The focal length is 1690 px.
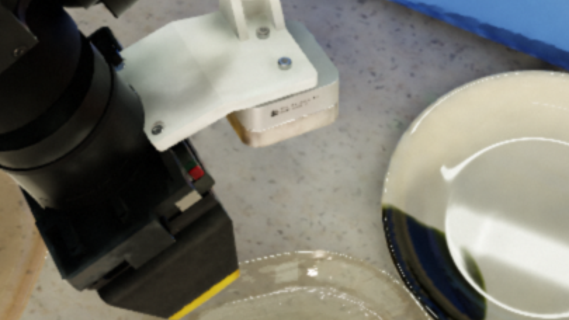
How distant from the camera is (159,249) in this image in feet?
2.101

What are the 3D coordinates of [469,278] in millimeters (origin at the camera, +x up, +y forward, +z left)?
(-54, 772, -84)

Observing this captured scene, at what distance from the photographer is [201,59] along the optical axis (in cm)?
65.3

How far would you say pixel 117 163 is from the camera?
0.635 m

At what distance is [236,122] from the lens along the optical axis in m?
0.660

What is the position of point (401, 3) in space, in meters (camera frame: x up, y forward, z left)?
(0.078, 0.840, -0.058)

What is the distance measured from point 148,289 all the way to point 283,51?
0.109m

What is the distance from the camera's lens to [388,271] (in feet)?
2.552

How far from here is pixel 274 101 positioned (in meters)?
0.646

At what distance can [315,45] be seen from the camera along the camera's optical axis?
0.669m

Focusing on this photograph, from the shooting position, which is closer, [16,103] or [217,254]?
[16,103]

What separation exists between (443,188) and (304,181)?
6.5 centimetres

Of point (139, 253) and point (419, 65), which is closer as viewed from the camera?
point (139, 253)

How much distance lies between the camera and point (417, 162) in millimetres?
791

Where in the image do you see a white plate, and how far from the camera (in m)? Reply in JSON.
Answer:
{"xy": [492, 246], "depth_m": 0.780}

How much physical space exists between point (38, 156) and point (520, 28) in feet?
0.960

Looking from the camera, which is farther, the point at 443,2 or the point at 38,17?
the point at 443,2
